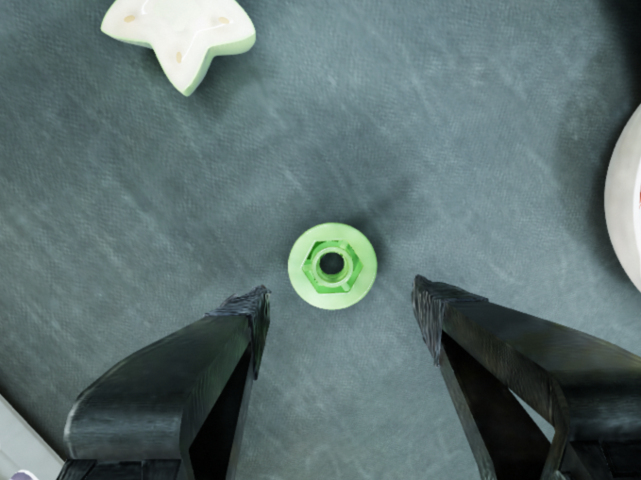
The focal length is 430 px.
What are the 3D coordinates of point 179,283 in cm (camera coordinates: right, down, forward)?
(-5.9, 1.8, 17.9)

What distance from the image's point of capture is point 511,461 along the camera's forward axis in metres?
0.10

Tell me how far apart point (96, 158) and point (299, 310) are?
0.337 ft

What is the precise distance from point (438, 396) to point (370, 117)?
12.3cm

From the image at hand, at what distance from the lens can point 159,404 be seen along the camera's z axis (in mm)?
72

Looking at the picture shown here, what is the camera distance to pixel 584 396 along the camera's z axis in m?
0.07

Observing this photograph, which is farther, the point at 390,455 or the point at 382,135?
the point at 390,455

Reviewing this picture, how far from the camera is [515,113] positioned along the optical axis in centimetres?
17.0

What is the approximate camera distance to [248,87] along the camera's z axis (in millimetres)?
166

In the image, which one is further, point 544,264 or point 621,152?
point 544,264

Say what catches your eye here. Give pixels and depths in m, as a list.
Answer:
- green nut (326,289): 0.172 m

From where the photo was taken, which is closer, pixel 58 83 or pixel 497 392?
pixel 497 392

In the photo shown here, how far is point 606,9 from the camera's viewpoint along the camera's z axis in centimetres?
16.4

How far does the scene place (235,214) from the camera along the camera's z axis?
174mm

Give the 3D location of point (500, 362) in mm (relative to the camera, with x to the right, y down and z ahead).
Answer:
(38, 26, 91)

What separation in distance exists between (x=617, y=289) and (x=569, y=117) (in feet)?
0.25

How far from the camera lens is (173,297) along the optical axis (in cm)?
18.0
